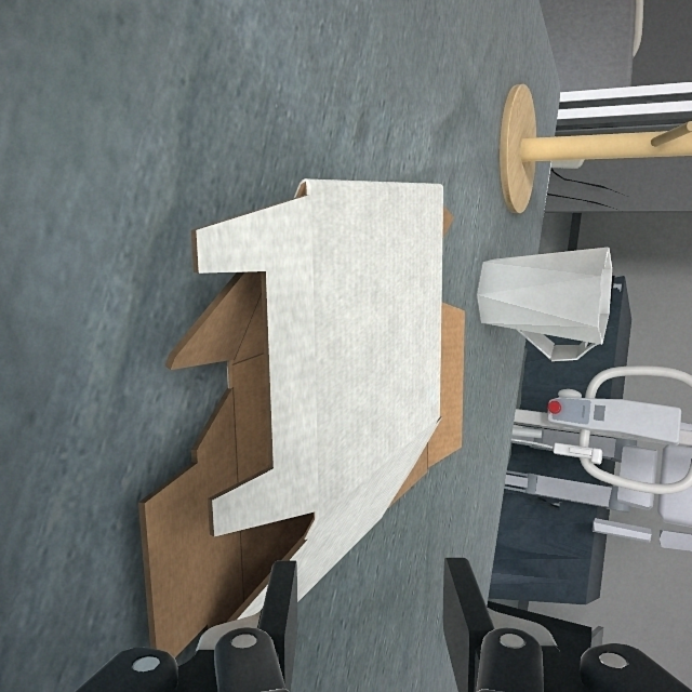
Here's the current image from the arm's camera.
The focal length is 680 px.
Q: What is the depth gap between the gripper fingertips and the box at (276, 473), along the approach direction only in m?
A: 0.069 m
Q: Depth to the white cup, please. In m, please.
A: 0.565 m
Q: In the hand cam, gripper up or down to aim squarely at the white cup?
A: up
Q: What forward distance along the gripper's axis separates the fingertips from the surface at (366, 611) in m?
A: 0.231 m
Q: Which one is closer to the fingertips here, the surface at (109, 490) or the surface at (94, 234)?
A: the surface at (109, 490)
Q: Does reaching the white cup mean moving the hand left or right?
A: right
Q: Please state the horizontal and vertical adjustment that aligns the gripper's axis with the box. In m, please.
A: left 0.032 m; up 0.008 m
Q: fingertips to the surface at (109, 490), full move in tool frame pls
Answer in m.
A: left 0.086 m; up 0.010 m; forward 0.046 m
